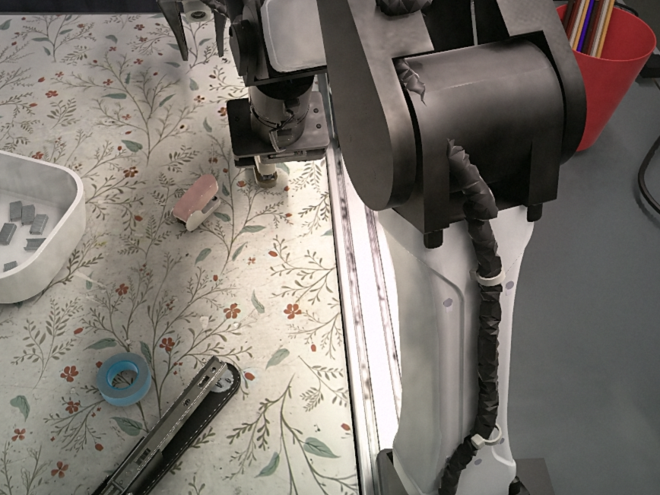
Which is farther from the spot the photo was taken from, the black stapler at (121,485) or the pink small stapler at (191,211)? pink small stapler
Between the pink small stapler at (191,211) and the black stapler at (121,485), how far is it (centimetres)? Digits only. 30.3
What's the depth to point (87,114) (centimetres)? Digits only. 82.7
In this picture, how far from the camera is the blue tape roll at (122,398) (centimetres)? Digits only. 55.7
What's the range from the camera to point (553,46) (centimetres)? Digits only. 25.6
